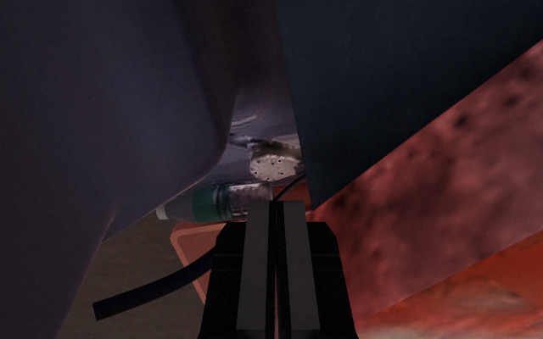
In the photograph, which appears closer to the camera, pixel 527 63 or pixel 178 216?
pixel 527 63

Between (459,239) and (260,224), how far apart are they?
0.04 meters

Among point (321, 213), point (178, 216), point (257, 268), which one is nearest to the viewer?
point (257, 268)

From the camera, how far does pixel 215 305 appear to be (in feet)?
0.26

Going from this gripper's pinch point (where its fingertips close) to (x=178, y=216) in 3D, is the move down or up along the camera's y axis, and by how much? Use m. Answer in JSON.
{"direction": "down", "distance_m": 0.048}

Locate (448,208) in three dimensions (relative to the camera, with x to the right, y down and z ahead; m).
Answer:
(0.039, 0.008, 0.090)

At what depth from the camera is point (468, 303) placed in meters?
0.09

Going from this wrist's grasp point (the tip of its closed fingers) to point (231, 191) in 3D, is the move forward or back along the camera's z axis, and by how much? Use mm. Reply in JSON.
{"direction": "forward", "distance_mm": 462}

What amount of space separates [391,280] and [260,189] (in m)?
0.46

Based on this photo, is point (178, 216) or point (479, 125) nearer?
point (479, 125)

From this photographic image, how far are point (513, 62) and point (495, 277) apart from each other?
0.05m

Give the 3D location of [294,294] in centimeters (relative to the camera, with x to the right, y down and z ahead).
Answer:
(0.4, 2.3, 7.6)

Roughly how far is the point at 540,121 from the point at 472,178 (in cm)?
1.7

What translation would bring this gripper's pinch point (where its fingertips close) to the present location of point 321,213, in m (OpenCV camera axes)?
(0.014, -0.005, 0.026)

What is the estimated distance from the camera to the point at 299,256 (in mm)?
84

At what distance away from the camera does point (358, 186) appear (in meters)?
0.12

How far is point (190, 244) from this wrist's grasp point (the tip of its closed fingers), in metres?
0.59

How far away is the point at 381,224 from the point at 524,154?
0.04 metres

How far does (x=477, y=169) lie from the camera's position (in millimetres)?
89

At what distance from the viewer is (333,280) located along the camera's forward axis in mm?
84

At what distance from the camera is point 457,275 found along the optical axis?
0.265 ft

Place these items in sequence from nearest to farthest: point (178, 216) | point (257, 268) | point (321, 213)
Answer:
point (257, 268), point (321, 213), point (178, 216)

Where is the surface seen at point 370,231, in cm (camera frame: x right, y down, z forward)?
(2.6, 1.6, 10.5)

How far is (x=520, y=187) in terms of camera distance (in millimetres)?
78

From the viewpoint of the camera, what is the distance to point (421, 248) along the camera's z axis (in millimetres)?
90

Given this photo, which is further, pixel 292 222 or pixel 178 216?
pixel 178 216

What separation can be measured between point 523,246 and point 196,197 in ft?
1.70
